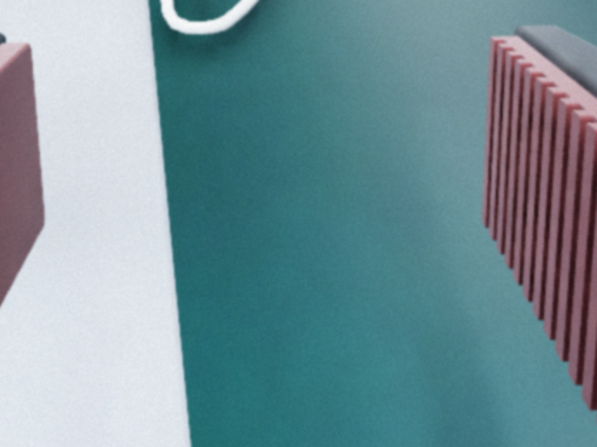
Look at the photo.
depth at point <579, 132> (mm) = 87
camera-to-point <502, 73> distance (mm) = 114
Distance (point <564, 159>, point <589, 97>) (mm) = 6
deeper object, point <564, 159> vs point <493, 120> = point <493, 120>
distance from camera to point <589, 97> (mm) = 92
